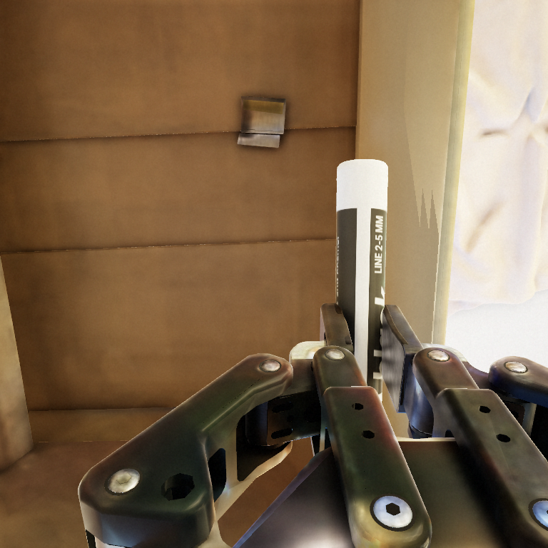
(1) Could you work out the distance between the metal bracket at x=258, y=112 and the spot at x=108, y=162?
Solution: 153 mm
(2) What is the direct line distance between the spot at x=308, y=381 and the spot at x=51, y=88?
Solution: 418 mm
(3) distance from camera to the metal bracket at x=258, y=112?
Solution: 418 mm
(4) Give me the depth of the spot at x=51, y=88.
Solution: 420 mm
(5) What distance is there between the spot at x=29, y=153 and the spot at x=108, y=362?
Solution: 226 mm
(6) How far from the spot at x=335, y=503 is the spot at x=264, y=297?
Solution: 391 mm
